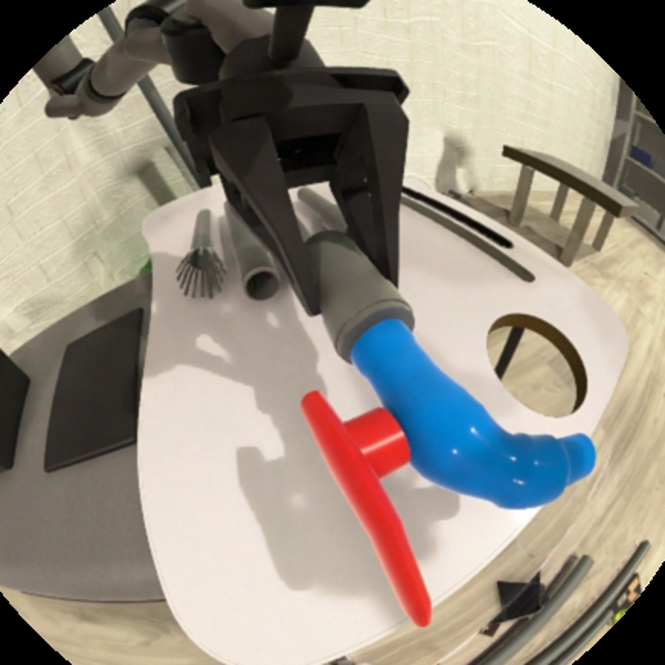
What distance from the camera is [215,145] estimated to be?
0.072 meters

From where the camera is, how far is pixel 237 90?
0.233ft

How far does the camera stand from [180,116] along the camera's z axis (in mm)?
71

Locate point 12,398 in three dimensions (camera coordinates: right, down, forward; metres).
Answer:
(-0.439, 0.082, 0.188)

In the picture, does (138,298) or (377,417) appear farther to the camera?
(138,298)

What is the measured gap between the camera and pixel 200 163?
0.112m

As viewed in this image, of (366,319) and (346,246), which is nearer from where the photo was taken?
(366,319)

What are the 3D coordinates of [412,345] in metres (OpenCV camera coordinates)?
(0.025, 0.004, 0.085)

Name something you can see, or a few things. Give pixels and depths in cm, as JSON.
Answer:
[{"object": "blue valve", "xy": [423, 421], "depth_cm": 6.7}, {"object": "dark flat blade", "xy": [438, 218], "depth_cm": 28.1}, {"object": "gray frayed pipe", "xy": [205, 261], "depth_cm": 23.3}, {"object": "low table", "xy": [526, 157], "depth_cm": 65.5}]

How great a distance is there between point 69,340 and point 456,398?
485 millimetres

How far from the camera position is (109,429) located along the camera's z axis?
18.9 cm

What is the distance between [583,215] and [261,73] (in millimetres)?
987

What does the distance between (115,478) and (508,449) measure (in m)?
0.275

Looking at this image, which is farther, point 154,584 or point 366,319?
point 154,584

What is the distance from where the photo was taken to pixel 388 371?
0.265ft

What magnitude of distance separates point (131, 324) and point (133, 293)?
9.1 cm

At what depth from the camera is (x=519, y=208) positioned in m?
0.797

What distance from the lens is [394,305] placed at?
0.291ft
